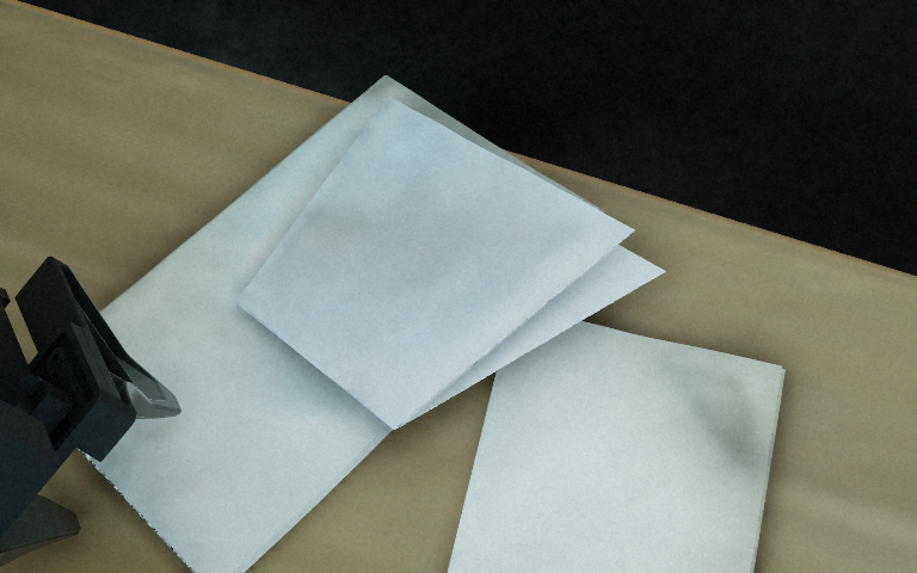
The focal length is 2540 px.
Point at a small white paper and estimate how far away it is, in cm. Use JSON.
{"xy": [422, 236], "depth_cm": 96.9}
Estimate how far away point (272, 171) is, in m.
1.01
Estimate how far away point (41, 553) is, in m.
0.95
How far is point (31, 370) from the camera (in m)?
0.86
